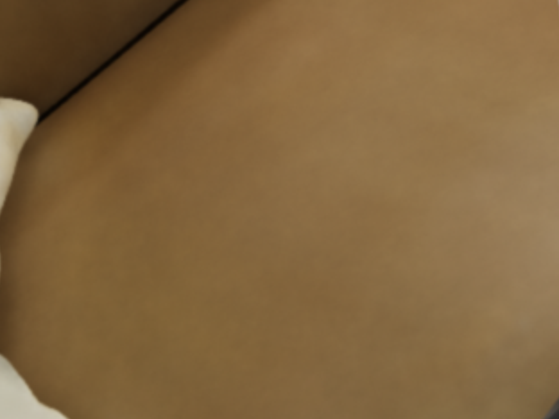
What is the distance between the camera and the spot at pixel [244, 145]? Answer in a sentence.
The spot at pixel [244, 145] sits about 70.2 centimetres away.
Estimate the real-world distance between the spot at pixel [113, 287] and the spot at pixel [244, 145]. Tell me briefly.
Around 9.1 centimetres.
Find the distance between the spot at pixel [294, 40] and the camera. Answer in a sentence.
The camera is 75.0 centimetres from the spot at pixel [294, 40].
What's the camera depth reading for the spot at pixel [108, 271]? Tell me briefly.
About 67.6 centimetres.
